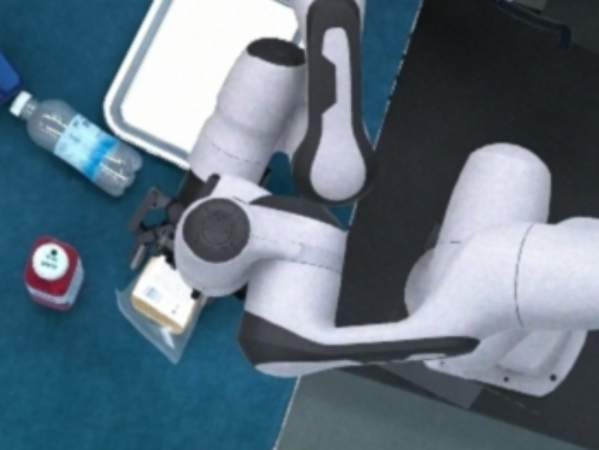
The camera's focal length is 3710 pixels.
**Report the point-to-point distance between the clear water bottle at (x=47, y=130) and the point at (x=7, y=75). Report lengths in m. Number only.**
0.09

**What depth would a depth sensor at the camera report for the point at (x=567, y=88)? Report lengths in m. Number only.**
5.13

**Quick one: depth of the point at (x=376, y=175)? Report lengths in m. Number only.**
4.25

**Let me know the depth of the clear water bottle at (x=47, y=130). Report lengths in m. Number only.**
4.43

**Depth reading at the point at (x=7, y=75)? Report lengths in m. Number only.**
4.46

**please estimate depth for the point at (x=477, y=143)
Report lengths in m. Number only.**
5.12

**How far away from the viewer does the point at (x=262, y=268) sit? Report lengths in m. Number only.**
3.89

